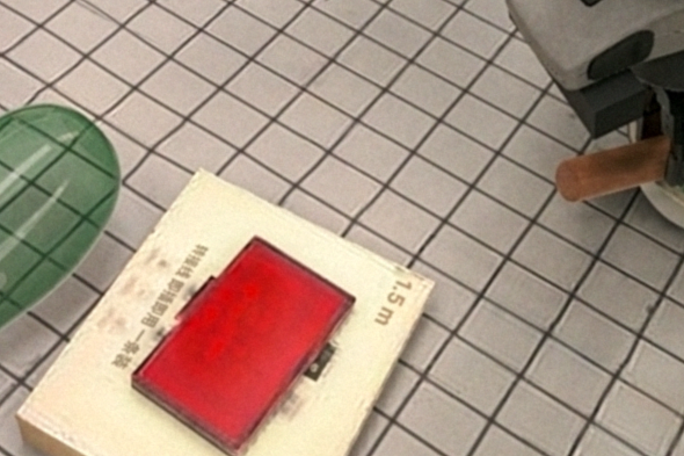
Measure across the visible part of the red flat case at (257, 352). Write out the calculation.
Physical size ~ 7.8 cm
Edge pixels: (189, 299), (295, 382)
Size in pixels = sqrt((295 - 189)**2 + (382 - 299)**2) = 135 px
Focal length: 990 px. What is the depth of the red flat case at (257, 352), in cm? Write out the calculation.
Depth = focal length * physical size / size in pixels = 990 * 7.8 / 135 = 57.2 cm
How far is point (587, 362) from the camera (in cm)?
61.7
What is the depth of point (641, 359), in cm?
62.1
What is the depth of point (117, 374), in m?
0.552
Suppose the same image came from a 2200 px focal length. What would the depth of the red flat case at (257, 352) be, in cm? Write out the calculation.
Depth = focal length * physical size / size in pixels = 2200 * 7.8 / 135 = 127.1 cm
